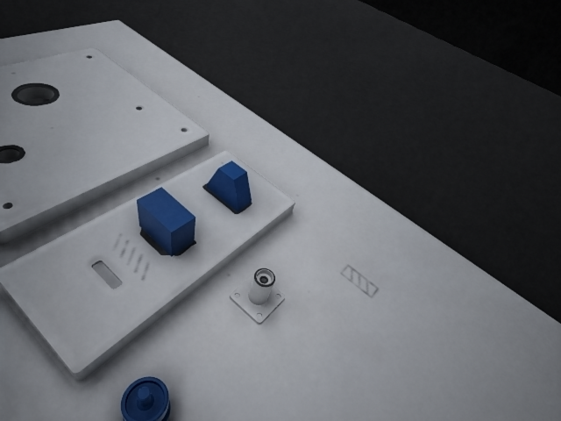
1. Ignore everything else; how wide is the blue small block @ (x=228, y=186)?
Around 0.02 m.
2. So which is further, the blue block @ (x=166, y=218) or the blue small block @ (x=228, y=186)?
The blue small block.
